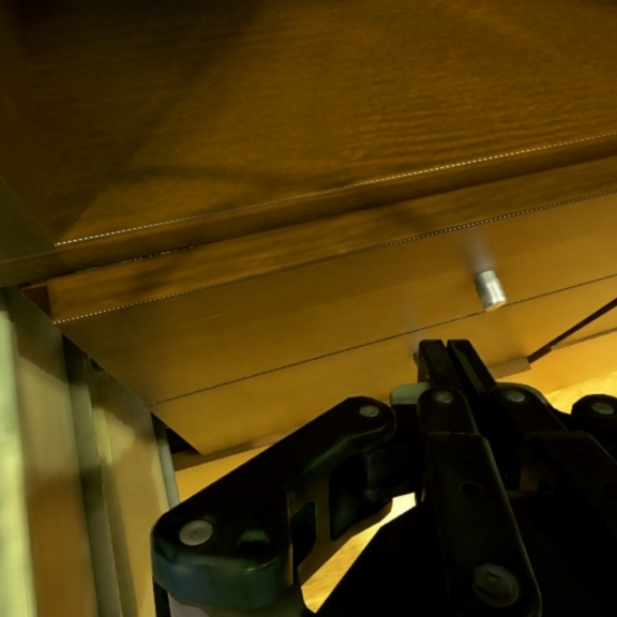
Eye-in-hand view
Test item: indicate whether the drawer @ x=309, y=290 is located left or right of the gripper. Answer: From the hand's current position, the drawer @ x=309, y=290 is to the left.
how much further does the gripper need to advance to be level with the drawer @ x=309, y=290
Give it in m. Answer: The along-axis distance from the fingertips to the drawer @ x=309, y=290 works out to 0.036 m.
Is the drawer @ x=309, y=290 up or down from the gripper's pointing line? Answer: In gripper coordinates, the vertical direction toward the drawer @ x=309, y=290 is up.
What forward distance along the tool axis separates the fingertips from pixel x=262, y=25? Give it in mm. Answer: For the fingertips to be even with pixel x=262, y=25, the arm must advance 68 mm.
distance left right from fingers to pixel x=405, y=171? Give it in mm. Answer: Measured left/right from the fingertips, pixel x=405, y=171 sits 11 mm left.
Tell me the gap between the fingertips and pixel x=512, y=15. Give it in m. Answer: Measured from the fingertips, pixel x=512, y=15 is 0.153 m away.
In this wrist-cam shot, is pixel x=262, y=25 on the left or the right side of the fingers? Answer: Pixel x=262, y=25 lies to the gripper's left.
